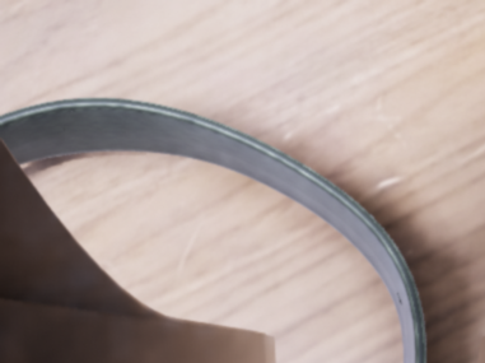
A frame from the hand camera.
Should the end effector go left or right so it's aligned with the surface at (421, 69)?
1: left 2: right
2: right

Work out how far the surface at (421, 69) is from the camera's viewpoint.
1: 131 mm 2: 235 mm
2: 235 mm

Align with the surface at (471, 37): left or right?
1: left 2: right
2: right

